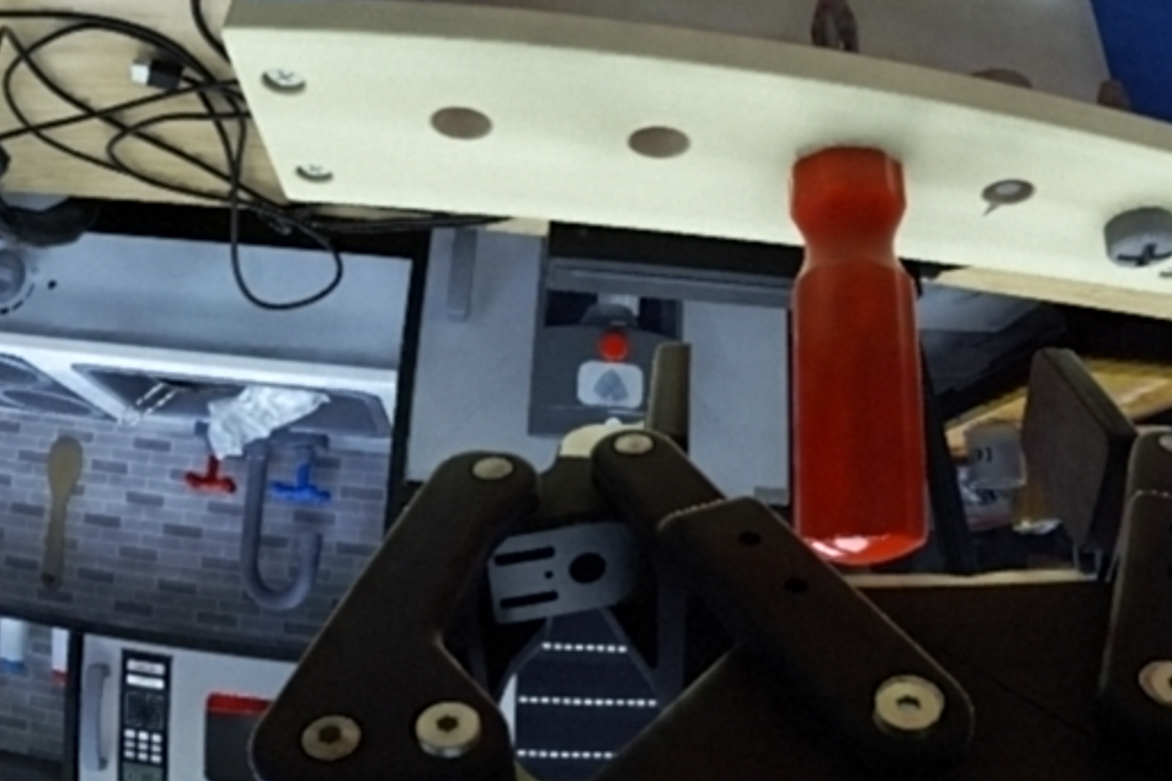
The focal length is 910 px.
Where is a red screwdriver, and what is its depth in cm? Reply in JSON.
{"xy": [862, 186], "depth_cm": 17.5}
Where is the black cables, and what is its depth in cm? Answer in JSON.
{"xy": [51, 87], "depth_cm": 34.3}
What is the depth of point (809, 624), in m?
0.081
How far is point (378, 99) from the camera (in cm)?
16.7
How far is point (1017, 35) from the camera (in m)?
0.253
